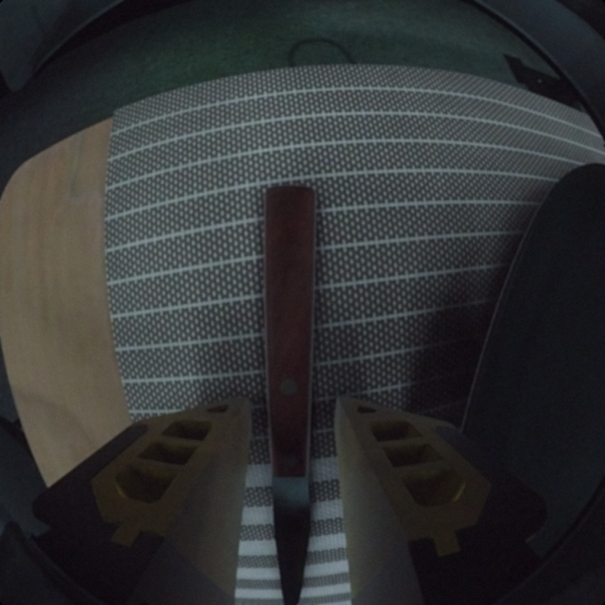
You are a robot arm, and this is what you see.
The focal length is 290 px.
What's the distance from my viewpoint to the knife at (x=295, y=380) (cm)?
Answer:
Around 8.7 cm.
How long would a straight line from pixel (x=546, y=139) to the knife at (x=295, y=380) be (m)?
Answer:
Straight line: 0.163 m.
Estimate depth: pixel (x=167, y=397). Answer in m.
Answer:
I'd estimate 0.097 m.
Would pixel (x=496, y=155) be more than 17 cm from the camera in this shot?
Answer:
no
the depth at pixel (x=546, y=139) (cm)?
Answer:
9.4 cm or so.
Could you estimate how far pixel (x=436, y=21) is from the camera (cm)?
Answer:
65.9 cm, roughly.
